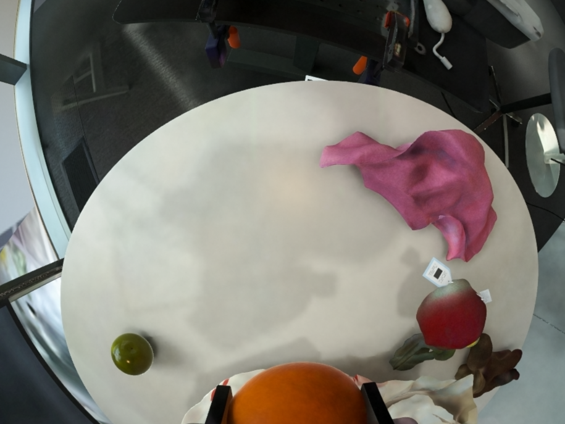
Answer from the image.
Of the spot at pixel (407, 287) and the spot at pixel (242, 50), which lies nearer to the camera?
the spot at pixel (407, 287)

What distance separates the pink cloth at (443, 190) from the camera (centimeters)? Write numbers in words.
twenty-one centimetres

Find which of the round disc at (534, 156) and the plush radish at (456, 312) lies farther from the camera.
the round disc

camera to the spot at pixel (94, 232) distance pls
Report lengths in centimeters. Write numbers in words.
twenty-seven centimetres

